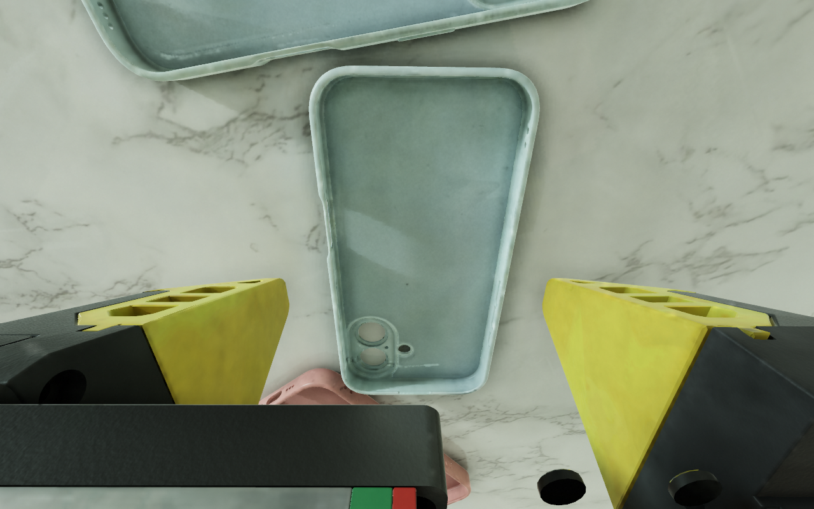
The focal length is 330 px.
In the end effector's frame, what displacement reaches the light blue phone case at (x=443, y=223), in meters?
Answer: right: 0.012 m / up: 0.018 m / forward: 0.022 m
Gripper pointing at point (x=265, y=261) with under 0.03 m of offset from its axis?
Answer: no
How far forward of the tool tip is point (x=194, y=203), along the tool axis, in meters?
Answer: ~0.024 m
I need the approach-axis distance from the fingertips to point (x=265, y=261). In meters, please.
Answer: ~0.027 m
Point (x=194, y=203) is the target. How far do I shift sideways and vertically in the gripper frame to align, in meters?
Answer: left: 0.088 m / up: 0.025 m
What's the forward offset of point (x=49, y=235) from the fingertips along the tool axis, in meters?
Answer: ~0.026 m
